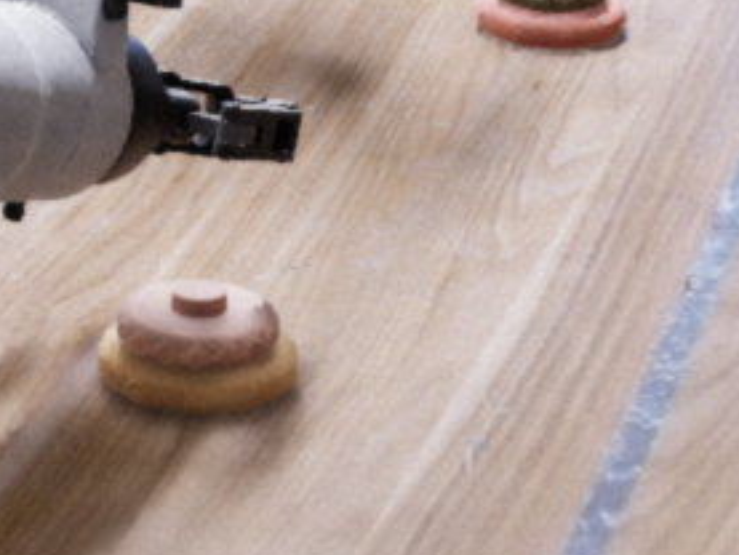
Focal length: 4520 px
how about the pink ring at pixel (x=158, y=313), is it farther than 0.9 m from the camera
Yes or no?
yes

How far from the yellow orange ring at pixel (x=153, y=382) is the surface at (x=233, y=238)?
The distance is about 0.21 m.

So how far away from us is the red ring at pixel (x=598, y=30) in this picture?
About 2.56 m.

What's the spatial distance between the red ring at pixel (x=598, y=30) and the surface at (x=76, y=116)?
Estimated: 0.66 m.

how far away is the surface at (x=230, y=524) from the camera in this shot
About 1.98 m.

What's the z-distance of the yellow orange ring at pixel (x=153, y=382) from the camera?
The yellow orange ring at pixel (x=153, y=382) sits about 2.08 m away.

Find the distance between the surface at (x=41, y=417) and the camera.
I'd say 2.07 m.

Is the surface at (x=233, y=238) nearer than 1 m to the camera or not? Yes or no?
no

